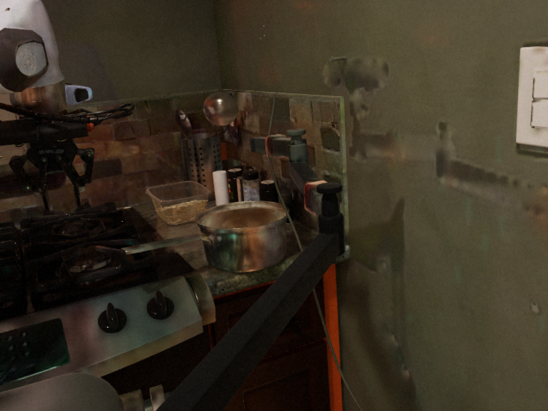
Q: What depth does the camera see the cooking spoon seen at 184,128 at in cm? No need to be exact. Leave out the unit.
A: 145
Q: What depth does the camera see the spot at pixel 534,342 at in cm? No need to be exact. Leave out the unit.
A: 71
Q: What depth does the camera see the stove knob seen at 155,307 at in cm? No need to be exact. Leave out the unit.
A: 90
Q: What depth does the camera see the soup ladle seen at 217,109 at in cm? No need to be exact. Leave out the unit.
A: 134
Q: What depth does the camera see the spot at pixel 389,56 at in cm? No need to be exact. Leave out the unit.
A: 86
Q: What depth does the camera see the steel saucepan seen at 250,230 at in cm? No need to be exact. Leave out the unit.
A: 94
Q: So how far away from us is the spot at pixel 106,134 in this picture in cm? No need to be exact. Leave out the unit.
A: 143
